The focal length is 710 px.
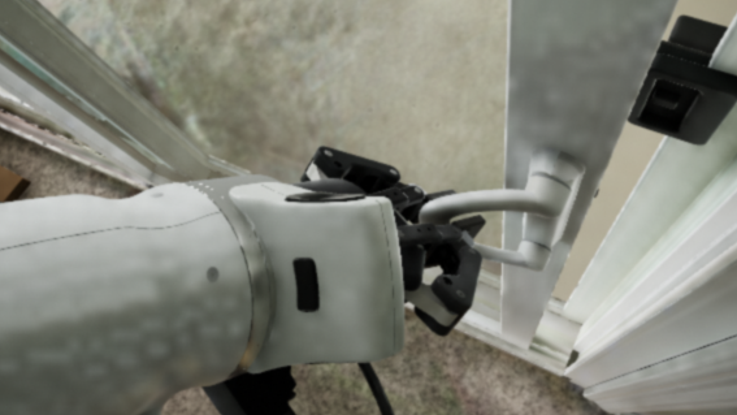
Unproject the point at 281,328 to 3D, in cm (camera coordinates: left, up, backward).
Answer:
(3.5, -4.9, -28.6)

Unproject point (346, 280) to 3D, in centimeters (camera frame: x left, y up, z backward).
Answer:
(0.8, -2.8, -27.2)

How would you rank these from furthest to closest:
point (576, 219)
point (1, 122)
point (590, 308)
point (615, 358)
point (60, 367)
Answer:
1. point (1, 122)
2. point (590, 308)
3. point (615, 358)
4. point (576, 219)
5. point (60, 367)

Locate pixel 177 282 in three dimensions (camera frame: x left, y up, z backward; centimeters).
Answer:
(6.9, -2.7, -25.5)

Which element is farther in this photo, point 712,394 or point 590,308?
point 590,308

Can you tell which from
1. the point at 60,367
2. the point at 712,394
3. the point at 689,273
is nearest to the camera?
the point at 60,367

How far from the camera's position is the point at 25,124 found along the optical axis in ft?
5.58

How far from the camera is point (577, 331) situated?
1.35m

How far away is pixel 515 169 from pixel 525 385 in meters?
1.03

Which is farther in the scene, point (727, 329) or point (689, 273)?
point (689, 273)

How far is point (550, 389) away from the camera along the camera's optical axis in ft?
4.47

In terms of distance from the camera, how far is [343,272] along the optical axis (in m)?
0.27

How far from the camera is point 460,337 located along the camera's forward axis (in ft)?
4.65

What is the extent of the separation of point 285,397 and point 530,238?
0.752 ft

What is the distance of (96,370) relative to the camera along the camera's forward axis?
22.8cm

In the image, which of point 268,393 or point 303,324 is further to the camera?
point 268,393

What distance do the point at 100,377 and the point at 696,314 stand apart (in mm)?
407

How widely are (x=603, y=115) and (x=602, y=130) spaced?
0.054 ft

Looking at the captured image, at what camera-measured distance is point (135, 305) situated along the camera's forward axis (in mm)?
237

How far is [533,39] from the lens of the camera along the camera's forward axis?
27.8 cm

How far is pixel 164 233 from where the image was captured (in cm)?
26.2

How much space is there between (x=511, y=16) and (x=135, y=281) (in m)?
0.17

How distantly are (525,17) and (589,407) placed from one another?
1.22 meters
